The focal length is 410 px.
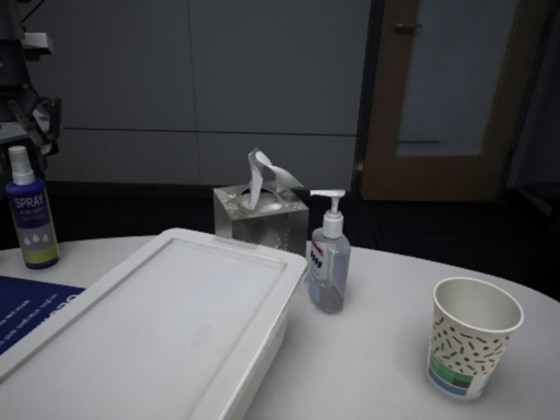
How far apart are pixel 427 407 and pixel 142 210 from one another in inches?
86.58

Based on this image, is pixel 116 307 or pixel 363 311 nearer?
pixel 116 307

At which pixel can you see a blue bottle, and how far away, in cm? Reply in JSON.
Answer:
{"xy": [38, 249], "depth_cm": 63.4}

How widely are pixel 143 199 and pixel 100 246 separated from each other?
190.3cm

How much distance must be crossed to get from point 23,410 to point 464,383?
1.345ft

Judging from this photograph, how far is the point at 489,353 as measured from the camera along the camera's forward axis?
16.06 inches

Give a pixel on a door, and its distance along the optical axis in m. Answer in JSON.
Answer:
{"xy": [403, 25], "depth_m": 2.070}

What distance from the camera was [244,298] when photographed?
0.43m

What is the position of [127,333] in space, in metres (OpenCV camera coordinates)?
(-0.141, 0.114, 0.379)

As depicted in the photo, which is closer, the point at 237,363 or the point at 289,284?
the point at 237,363

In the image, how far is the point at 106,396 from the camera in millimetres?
318

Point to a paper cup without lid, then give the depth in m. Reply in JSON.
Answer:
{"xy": [471, 304], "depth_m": 0.471}

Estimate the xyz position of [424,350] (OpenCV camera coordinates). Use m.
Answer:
(0.183, 0.178, 0.518)

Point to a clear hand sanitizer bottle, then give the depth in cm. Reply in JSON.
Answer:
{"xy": [327, 276], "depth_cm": 54.3}

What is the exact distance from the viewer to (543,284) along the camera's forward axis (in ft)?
3.16

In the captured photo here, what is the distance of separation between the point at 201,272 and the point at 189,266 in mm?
20

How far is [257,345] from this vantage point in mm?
362

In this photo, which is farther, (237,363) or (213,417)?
(237,363)

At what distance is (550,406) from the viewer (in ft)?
1.47

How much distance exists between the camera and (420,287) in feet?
2.08

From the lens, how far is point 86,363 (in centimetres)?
34.6
